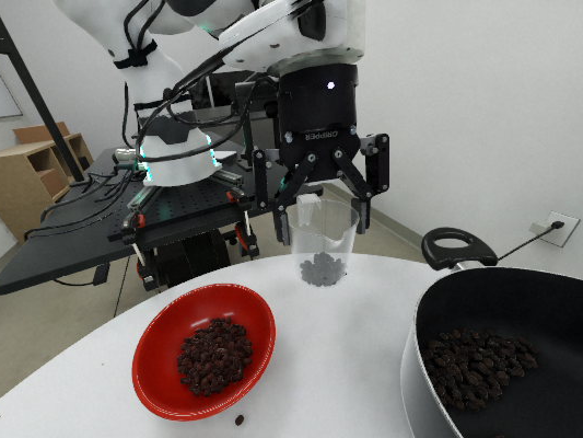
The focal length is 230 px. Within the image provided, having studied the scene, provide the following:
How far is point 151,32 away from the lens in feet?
1.347

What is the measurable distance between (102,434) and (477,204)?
149.4 cm

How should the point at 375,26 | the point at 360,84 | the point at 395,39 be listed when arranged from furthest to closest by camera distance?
the point at 360,84 > the point at 375,26 > the point at 395,39

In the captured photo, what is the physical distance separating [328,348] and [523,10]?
1.333 metres

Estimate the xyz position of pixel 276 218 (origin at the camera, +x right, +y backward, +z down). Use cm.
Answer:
(-2.0, -24.8, -0.1)

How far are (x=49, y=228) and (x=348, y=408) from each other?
1.964 feet

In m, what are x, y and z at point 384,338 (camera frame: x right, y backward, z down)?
(0.118, -0.320, 0.158)

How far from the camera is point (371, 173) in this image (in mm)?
272

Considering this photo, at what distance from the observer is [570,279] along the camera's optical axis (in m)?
0.268

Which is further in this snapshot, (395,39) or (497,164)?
(395,39)

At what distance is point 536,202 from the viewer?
3.356 feet

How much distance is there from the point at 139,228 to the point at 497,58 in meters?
1.408

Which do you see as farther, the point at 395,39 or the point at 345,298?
the point at 395,39

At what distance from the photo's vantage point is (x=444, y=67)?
1193 millimetres

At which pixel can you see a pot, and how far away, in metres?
(537, 313), 0.297 metres

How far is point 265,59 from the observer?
0.172 meters

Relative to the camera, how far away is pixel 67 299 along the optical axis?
127.0 cm

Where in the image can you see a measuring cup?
[316,263]

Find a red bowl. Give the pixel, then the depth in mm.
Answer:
[149,370], 244 mm

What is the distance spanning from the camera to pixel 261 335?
0.292 meters
